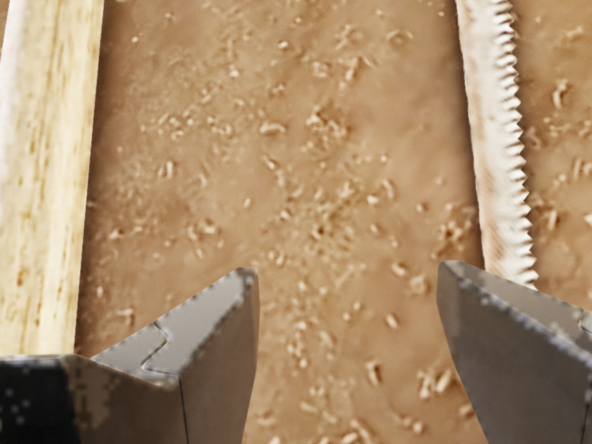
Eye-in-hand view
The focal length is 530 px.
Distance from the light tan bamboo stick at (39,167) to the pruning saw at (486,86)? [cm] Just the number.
15.4
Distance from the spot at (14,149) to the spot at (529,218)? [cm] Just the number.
17.2
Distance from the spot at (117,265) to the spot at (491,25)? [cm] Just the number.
16.2
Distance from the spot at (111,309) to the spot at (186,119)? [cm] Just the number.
7.7
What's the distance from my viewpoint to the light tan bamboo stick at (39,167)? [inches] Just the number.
6.9
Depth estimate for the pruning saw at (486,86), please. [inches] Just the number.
7.2
